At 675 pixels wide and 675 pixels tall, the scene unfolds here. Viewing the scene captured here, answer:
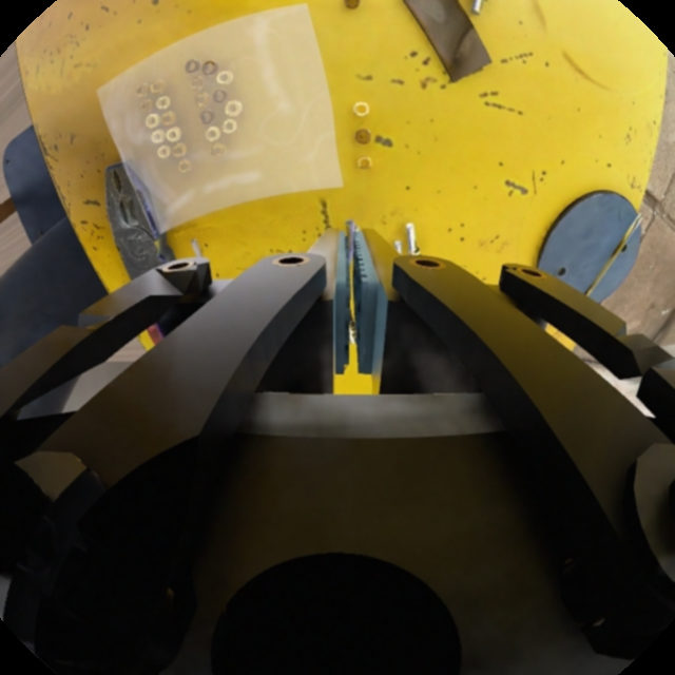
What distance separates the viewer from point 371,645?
0.012 metres

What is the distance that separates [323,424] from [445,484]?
0.011 meters

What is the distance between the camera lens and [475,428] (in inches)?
0.89

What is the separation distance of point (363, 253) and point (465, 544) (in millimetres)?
71

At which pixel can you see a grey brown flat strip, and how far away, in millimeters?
[440, 20], 64 millimeters

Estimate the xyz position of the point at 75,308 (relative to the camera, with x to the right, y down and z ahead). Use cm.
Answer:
(-26.6, -2.9, 22.5)

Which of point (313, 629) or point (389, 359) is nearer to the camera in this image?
point (313, 629)

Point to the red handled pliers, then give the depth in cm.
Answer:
[135,227], 12.3 cm

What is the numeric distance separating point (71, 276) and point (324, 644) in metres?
0.354

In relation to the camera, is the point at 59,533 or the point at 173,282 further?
the point at 173,282

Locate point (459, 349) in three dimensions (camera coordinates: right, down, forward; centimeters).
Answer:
(1.2, 0.1, 2.9)

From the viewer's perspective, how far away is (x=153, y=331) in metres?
0.175

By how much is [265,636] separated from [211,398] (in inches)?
0.71

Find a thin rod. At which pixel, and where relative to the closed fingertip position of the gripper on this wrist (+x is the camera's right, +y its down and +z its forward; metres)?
(589,291), offset (0.158, 0.000, 0.035)

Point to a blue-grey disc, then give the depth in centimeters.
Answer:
[594, 240], 12.4 centimeters

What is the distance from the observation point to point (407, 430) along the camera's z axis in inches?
0.91

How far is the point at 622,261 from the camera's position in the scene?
129 millimetres

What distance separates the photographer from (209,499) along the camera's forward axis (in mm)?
16

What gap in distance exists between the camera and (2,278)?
0.535 ft

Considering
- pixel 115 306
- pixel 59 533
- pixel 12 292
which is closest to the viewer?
pixel 59 533

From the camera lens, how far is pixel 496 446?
0.020 m
